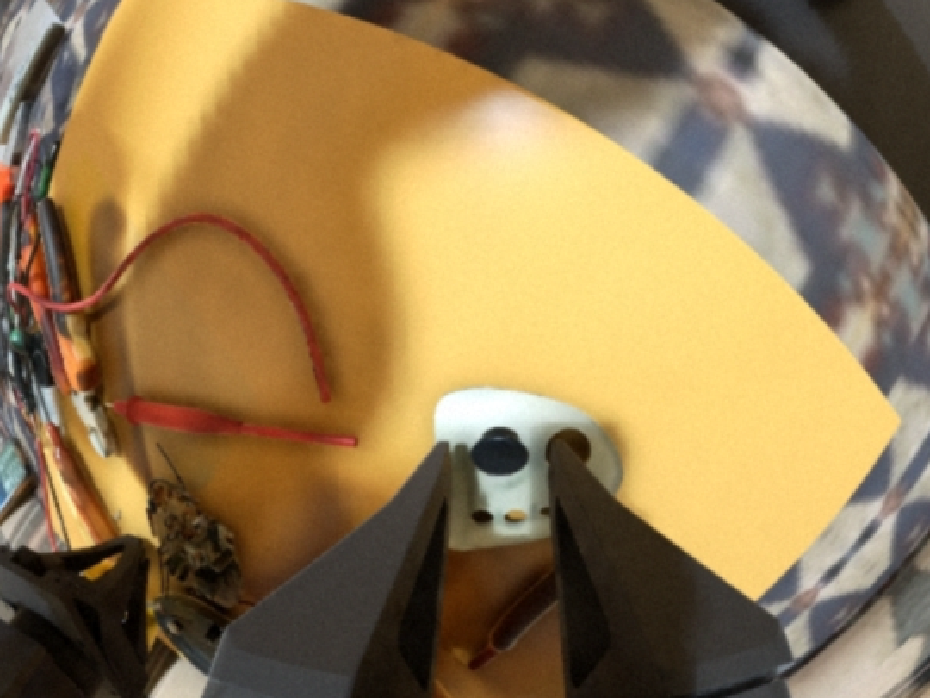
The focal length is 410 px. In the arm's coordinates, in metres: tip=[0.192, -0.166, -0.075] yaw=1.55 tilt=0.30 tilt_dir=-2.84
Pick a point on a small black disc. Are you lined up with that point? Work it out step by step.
Small black disc: at (500, 445)
Where the gripper would land: (502, 446)
Offset right in the picture: about 0.000 m
Offset up in the picture: about 0.001 m
Picture right, in the arm's axes = (cos(yaw), sin(yaw)) = (cos(1.55), sin(1.55)) = (0.021, 1.000)
Picture up, in the arm's axes = (-sin(yaw), cos(yaw)) = (-1.000, 0.021)
Move = offset right * picture right + offset up * picture up = 0.000 * (0.021, 1.000) + 0.001 * (-1.000, 0.021) = (-0.001, 0.000) m
New position = tip + move = (0.192, -0.166) + (-0.001, 0.000) = (0.191, -0.166) m
Distance to move = sqrt((-0.001)^2 + 0.000^2) = 0.001 m
Lined up (within 0.02 m)? 0.001 < 0.02, so yes
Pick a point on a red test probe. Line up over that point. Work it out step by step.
Red test probe: at (147, 416)
Where the gripper would land: (502, 446)
Offset right in the picture: about -0.156 m
Offset up in the picture: about -0.005 m (measured in the arm's xy plane; from this camera angle, the point appears above the landing spot)
Picture right, in the arm's axes = (cos(yaw), sin(yaw)) = (cos(1.55), sin(1.55)) = (0.021, 1.000)
Picture up, in the arm's axes = (-sin(yaw), cos(yaw)) = (-1.000, 0.021)
Move = offset right * picture right + offset up * picture up = -0.156 * (0.021, 1.000) + (-0.005) * (-1.000, 0.021) = (0.002, -0.156) m
New position = tip + move = (0.192, -0.166) + (0.002, -0.156) = (0.194, -0.322) m
Distance to move = sqrt(0.002^2 + (-0.156)^2) = 0.156 m
Lined up to begin with (within 0.02 m)? 0.156 >= 0.02, so no
